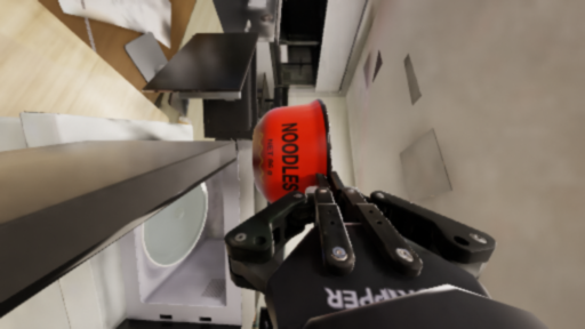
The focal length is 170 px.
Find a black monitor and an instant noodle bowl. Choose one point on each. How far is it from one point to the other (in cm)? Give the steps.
Black monitor: at (200, 62), depth ≈ 76.5 cm
Instant noodle bowl: at (301, 128), depth ≈ 16.6 cm
Difference in the image plane ≈ 58.3 cm
Depth difference = 76.5 − 16.6 = 59.9 cm
Straight-line distance = √(difference in the image plane² + depth difference²) = √(58.3² + 59.9²) = 83.6 cm
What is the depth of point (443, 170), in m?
1.535
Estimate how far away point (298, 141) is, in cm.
16.2
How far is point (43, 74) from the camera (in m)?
0.458
